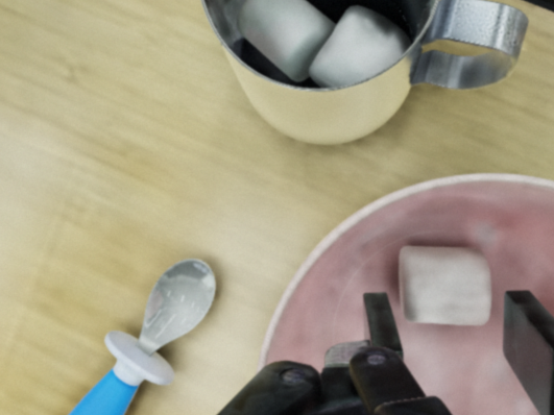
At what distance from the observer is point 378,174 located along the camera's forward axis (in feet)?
0.754

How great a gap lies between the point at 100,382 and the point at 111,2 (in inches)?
6.47

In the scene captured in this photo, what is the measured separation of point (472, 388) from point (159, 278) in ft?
0.445

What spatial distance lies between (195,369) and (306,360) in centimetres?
5.4

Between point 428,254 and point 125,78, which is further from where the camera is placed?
point 125,78

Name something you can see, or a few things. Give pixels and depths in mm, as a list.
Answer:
- blue handled utensil (195,295): 237 mm
- marshmallow (443,291): 191 mm

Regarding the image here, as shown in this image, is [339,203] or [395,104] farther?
[339,203]

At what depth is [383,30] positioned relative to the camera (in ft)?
0.651

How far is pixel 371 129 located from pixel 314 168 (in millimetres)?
30

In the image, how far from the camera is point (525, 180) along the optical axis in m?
0.136

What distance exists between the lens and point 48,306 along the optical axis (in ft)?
0.820

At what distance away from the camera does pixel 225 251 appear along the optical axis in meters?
0.239

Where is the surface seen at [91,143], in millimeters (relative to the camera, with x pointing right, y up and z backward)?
(-82, 29, -248)

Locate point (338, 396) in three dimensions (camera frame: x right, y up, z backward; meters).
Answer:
(0.013, -0.040, -0.118)

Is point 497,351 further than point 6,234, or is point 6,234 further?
point 6,234

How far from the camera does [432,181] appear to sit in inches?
5.50

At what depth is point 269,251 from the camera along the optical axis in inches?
9.30

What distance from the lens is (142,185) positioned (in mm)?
244
